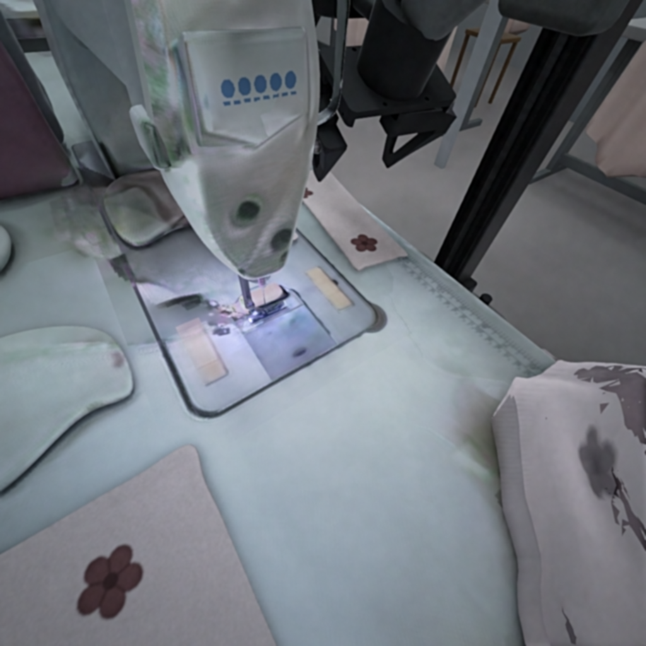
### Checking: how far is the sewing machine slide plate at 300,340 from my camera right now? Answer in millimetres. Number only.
266

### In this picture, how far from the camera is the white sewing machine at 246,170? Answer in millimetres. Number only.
151

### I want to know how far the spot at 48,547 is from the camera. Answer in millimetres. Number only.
171

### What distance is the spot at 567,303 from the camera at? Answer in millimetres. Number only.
1413

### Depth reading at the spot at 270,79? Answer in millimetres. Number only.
128

